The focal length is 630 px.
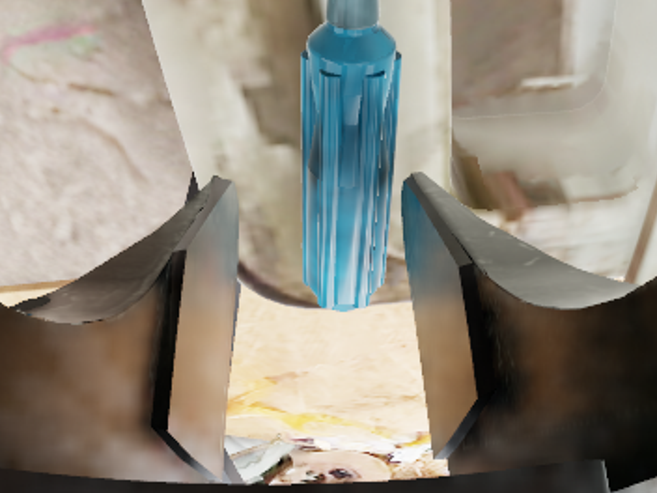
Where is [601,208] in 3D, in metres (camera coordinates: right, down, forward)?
(0.082, -0.010, 0.177)

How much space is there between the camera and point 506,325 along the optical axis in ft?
0.251

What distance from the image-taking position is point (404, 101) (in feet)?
0.493

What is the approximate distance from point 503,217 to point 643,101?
55 mm

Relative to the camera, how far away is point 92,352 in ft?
0.203

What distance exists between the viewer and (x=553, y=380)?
61 millimetres

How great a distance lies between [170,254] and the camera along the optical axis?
0.097 metres

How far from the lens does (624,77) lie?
0.589 feet

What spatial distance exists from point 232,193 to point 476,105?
0.346 ft

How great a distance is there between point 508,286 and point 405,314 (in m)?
0.575

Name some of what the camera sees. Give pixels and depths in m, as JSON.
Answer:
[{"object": "blue handled screwdriver", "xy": [333, 144], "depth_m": 0.135}]

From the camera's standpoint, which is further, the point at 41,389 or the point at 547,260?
the point at 547,260

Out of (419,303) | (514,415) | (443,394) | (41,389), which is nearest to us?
(41,389)

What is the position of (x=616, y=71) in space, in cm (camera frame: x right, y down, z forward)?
(9.4, -5.5, 18.5)

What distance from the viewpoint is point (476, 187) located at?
0.607 ft

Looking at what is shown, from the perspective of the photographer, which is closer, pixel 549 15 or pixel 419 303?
pixel 419 303

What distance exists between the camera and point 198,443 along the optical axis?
101 mm

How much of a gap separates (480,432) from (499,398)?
0.014 metres
